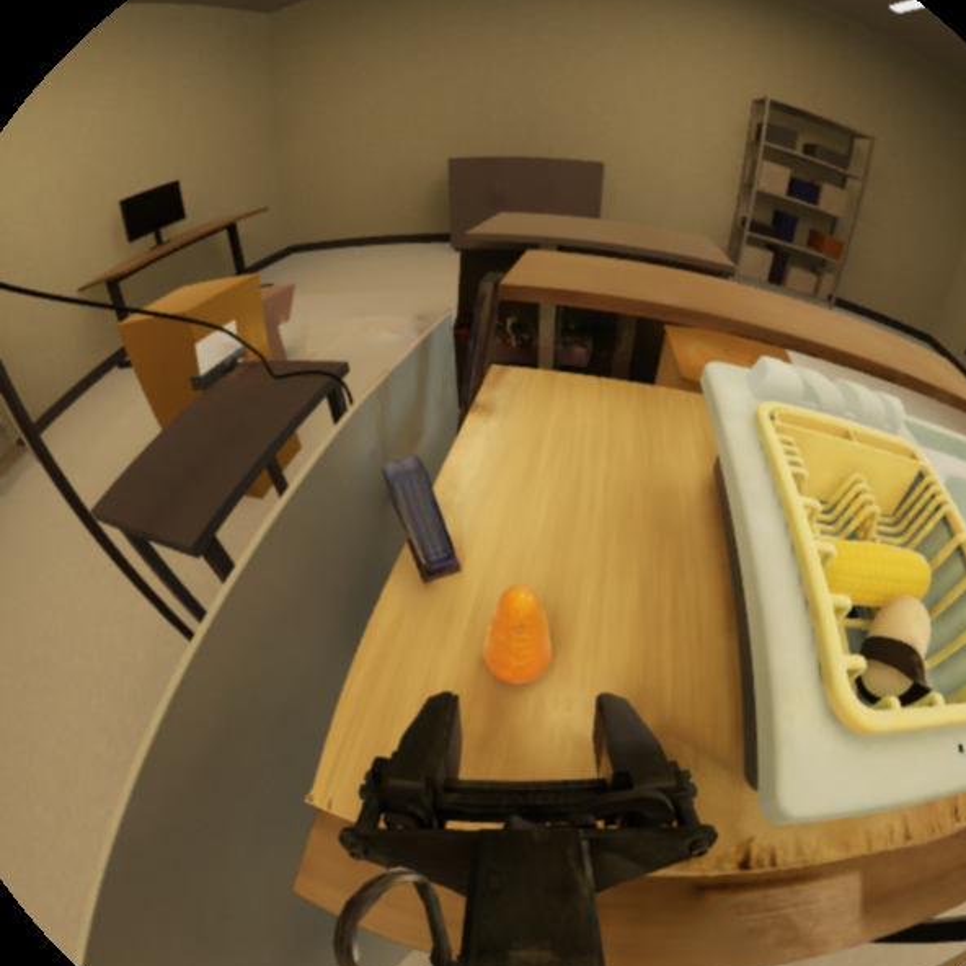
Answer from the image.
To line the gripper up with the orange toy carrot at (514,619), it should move 0.5 cm to the left and 3.0 cm up.
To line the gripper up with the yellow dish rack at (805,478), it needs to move 13.1 cm to the right.
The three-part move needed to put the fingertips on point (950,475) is 28.4 cm to the right, 8.9 cm up and 6.2 cm forward.
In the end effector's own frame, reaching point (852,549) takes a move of 15.6 cm to the right, 5.3 cm up and 2.9 cm forward.
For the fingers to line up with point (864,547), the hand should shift 16.5 cm to the right.
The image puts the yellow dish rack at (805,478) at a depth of 17.8 cm.
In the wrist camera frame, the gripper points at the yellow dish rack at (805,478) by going up.
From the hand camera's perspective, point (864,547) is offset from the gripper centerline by 5.4 cm up.
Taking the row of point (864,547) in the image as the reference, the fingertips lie below it.
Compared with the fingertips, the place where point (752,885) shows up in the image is lower.
